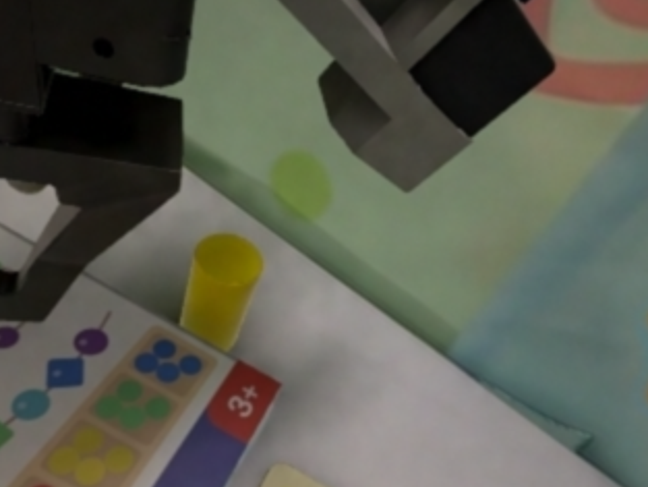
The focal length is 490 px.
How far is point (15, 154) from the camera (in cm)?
6.8
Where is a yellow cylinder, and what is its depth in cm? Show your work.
Location: (220, 291)
Endpoints: (190, 277), (250, 300)
Size in pixels = √((250 - 190)² + (300 - 277)²) = 64 px
Real size ≈ 2.7 cm
Distance from the camera = focal length × real size / size in pixels = 490 × 2.7 / 64 = 20.7 cm
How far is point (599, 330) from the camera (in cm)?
25.3
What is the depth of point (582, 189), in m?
0.220
